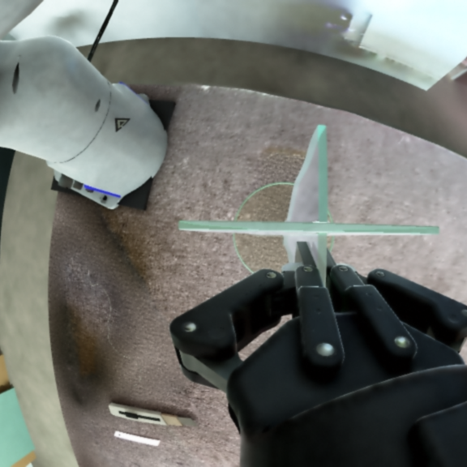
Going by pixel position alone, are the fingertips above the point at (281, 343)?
Yes

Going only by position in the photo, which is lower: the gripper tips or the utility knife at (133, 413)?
The utility knife at (133, 413)

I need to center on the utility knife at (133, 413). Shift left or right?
Left

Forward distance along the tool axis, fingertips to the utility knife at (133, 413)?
About 53 mm

